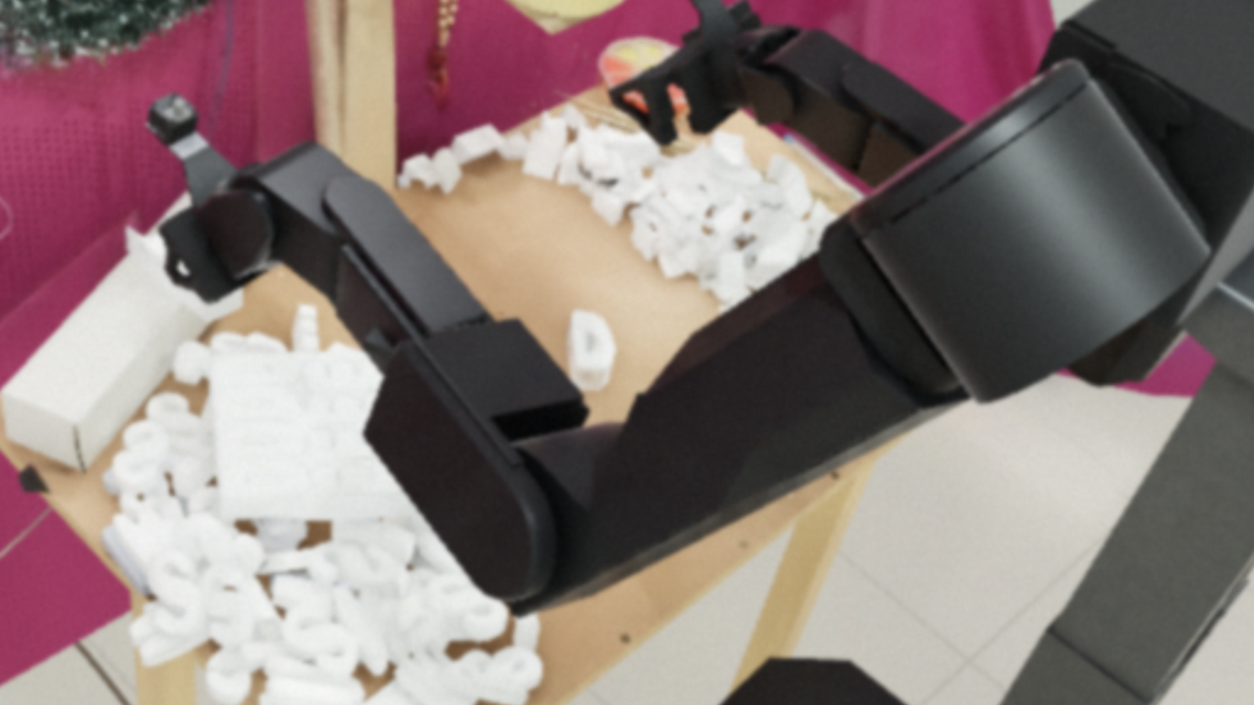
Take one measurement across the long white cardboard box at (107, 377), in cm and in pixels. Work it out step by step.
Physical size ≈ 8.6 cm
Edges: (54, 333), (140, 405)
Apparent size = √((140 - 54)² + (405 - 333)²) = 112 px
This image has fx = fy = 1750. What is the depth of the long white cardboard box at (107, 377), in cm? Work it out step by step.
Distance = focal length · physical size / apparent size = 1750 · 8.6 / 112 = 134.4 cm
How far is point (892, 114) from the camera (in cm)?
135.1
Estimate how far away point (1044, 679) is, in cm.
110.5
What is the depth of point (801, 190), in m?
1.618
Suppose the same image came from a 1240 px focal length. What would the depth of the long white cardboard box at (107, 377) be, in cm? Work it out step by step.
Distance = focal length · physical size / apparent size = 1240 · 8.6 / 112 = 95.2 cm
